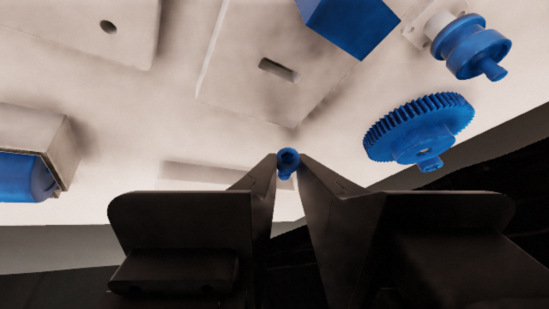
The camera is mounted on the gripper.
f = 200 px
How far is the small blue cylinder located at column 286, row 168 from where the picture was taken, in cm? 10.0
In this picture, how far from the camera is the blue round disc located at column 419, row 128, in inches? 4.6
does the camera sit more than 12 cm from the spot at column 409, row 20 No.
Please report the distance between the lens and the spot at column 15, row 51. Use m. 0.062
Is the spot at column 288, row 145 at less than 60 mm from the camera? No.
